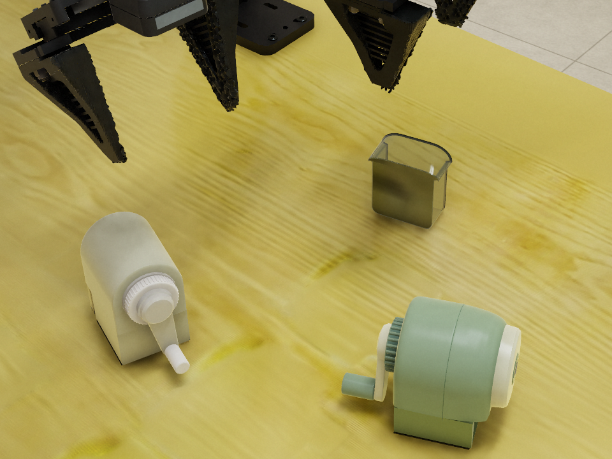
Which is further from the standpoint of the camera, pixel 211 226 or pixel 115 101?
pixel 115 101

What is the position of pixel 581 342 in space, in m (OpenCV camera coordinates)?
(0.179, 0.074, 0.812)

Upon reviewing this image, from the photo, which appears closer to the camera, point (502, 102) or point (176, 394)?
point (176, 394)

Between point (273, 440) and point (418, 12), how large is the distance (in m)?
0.272

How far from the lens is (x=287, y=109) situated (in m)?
1.022

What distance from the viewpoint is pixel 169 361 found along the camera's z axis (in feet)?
2.577

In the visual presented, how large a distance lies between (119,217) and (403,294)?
20.1 centimetres

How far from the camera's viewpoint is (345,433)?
759 millimetres

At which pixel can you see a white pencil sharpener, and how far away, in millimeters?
[133, 259], 768 millimeters

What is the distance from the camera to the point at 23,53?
28.46 inches

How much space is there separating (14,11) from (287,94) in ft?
0.964

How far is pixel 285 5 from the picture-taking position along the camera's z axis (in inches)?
44.48

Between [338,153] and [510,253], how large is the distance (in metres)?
0.170

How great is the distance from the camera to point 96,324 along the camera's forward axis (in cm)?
83.7

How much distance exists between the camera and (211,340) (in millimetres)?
822

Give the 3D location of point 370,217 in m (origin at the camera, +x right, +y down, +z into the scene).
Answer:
(0.047, -0.009, 0.915)

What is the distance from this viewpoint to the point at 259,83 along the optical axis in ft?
3.452

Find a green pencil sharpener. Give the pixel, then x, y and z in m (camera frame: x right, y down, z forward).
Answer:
(452,358), at (0.084, 0.073, 0.710)

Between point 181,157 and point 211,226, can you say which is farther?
point 181,157
